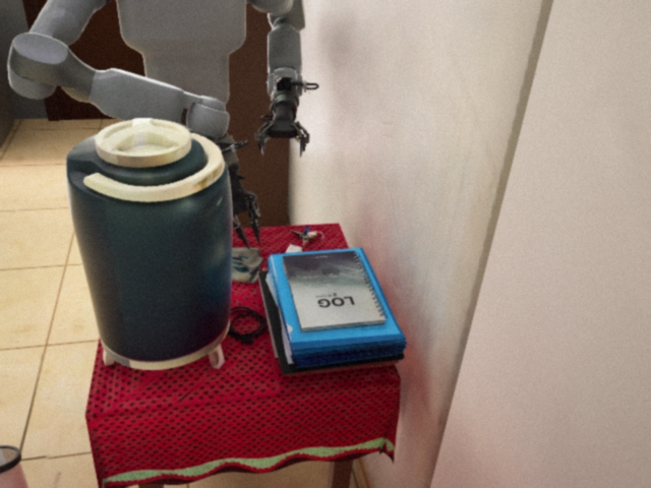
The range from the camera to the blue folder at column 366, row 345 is 1082 millimeters.
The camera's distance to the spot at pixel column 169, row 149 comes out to 877 millimeters.
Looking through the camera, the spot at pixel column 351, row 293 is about 1190 millimeters away.
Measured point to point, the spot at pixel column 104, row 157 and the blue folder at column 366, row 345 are 563 millimeters apart.
